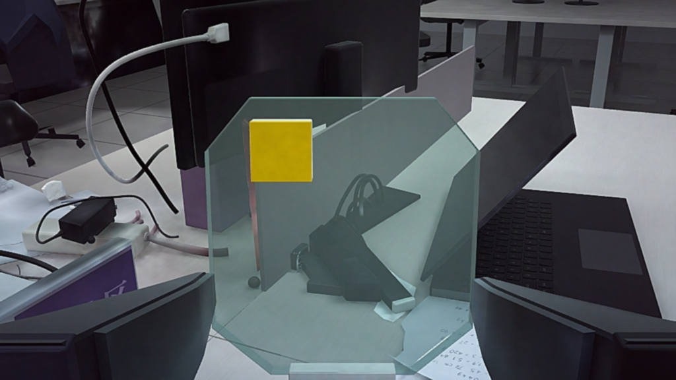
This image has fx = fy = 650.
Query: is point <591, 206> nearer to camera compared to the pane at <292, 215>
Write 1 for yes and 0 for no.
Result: 0
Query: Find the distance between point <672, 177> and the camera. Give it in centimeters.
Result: around 115 cm
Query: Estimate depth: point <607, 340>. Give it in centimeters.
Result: around 11 cm
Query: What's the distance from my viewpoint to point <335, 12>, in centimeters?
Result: around 93 cm
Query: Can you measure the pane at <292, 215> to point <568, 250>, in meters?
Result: around 0.76 m
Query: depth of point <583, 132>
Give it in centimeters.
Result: around 141 cm
